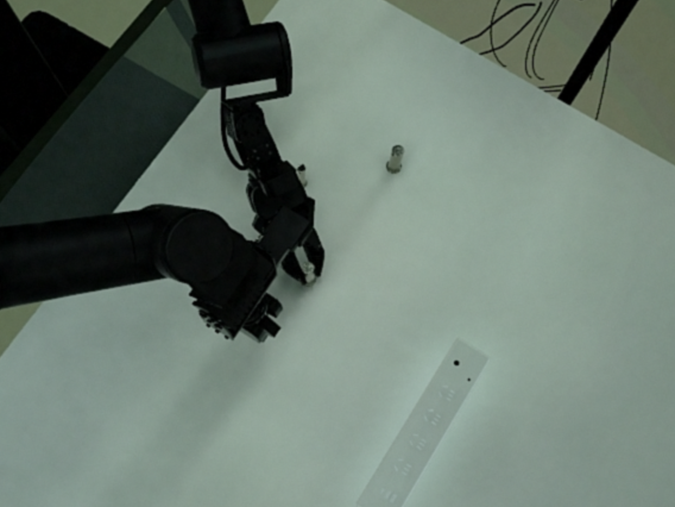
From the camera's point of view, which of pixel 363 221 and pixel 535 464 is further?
pixel 363 221

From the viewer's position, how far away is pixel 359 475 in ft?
3.57

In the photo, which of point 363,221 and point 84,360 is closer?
point 84,360

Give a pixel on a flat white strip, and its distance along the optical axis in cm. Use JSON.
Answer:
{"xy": [414, 442], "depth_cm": 109.9}

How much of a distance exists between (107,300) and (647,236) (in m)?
0.86

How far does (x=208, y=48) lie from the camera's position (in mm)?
970

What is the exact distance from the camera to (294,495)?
42.37 inches

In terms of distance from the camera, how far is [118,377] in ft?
3.65

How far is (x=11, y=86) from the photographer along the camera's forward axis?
135.8cm

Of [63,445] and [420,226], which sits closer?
[63,445]

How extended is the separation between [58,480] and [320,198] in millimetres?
569

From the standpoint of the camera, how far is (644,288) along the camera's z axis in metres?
1.18

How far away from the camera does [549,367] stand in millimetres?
1141

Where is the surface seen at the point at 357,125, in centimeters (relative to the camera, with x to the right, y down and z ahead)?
(3.3, -21.4, 124.3)

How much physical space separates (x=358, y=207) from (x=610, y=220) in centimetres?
41.3

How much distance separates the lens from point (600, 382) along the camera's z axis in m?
1.14

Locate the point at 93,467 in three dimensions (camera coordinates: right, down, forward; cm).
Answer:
(-35.0, 30.6, 107.8)

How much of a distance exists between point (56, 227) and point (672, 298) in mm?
933
